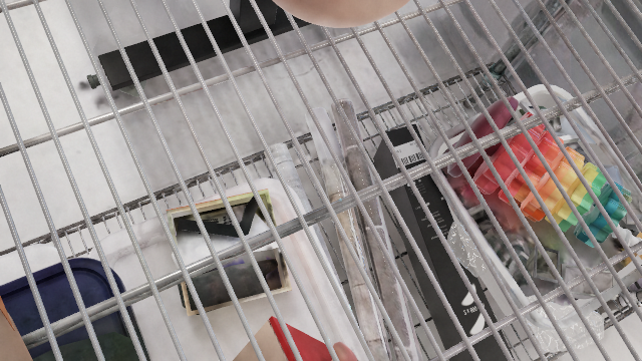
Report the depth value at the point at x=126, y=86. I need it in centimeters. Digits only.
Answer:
113.7
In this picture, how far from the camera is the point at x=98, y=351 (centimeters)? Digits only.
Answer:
32.7
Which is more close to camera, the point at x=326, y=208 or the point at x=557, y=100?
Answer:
point at x=326, y=208
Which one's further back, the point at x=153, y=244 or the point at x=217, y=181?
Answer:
point at x=153, y=244
